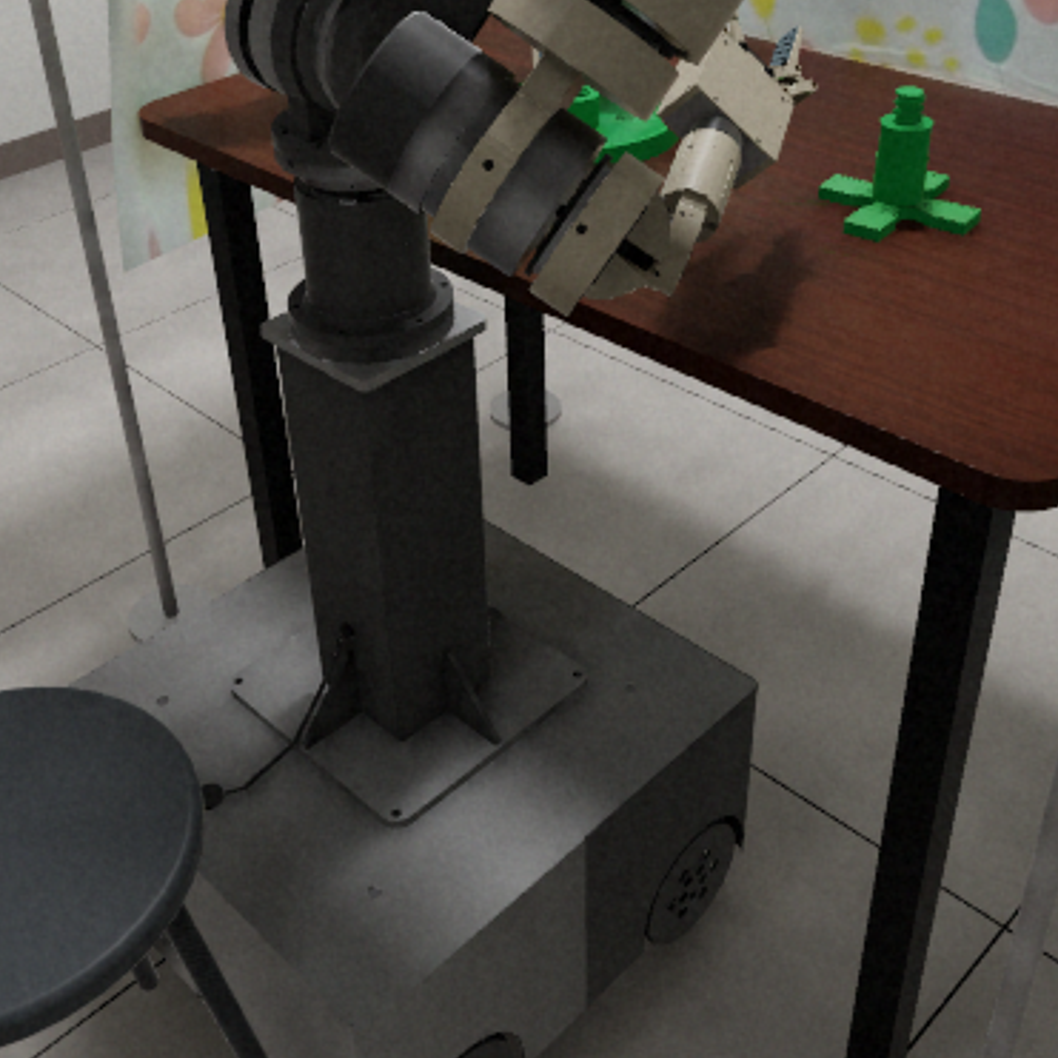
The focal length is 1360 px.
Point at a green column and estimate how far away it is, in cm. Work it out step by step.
Position in the image: (894, 172)
Opposite edges: (896, 205), (911, 85)
Apparent span = √((911 - 896)² + (205 - 85)²) = 121 px
Real span ≈ 9.9 cm
Distance = focal length × real span / apparent span = 1360 × 9.9 / 121 = 111.3 cm
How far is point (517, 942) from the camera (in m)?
1.145
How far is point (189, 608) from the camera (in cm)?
188.1
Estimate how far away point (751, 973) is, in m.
1.377
